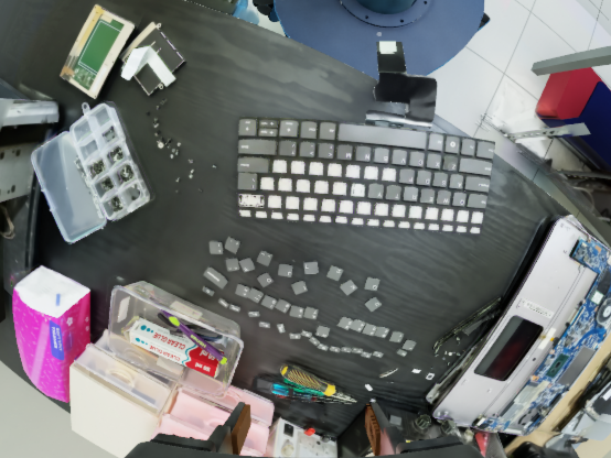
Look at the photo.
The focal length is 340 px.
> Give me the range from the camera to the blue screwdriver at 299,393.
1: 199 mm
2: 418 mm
2
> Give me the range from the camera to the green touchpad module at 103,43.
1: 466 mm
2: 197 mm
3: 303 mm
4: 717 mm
3
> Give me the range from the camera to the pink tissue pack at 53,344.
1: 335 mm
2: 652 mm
1
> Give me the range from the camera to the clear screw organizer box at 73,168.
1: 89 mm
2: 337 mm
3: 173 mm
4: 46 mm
2
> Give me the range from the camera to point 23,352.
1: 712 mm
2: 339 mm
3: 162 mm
2
